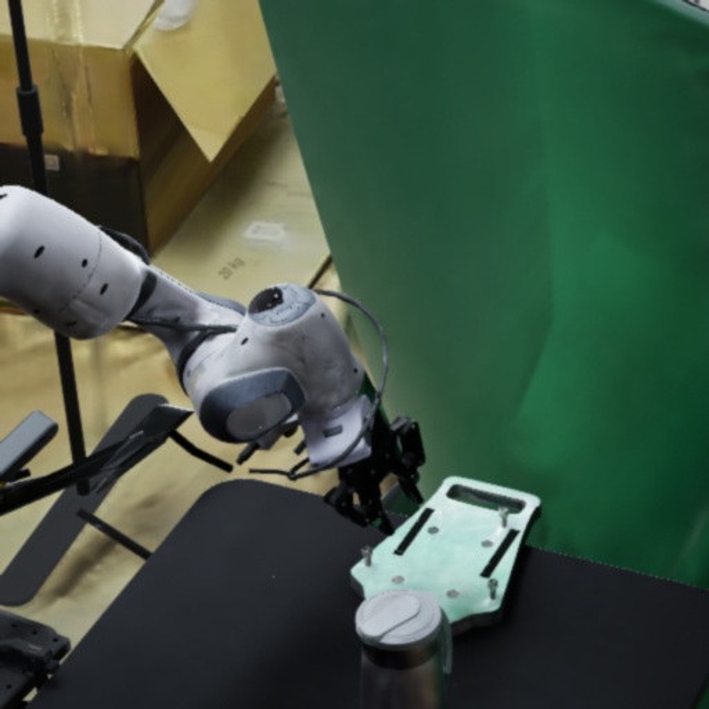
depth at the white lid at [406, 607] = 2.49 m.
camera range to the spot at [369, 625] = 2.47 m.
est. distance the spot at [483, 704] to the white lid at [406, 607] = 0.28 m.
the spot at [515, 618] distance to camera = 2.83 m.
the spot at [191, 370] depth estimate = 2.60 m.
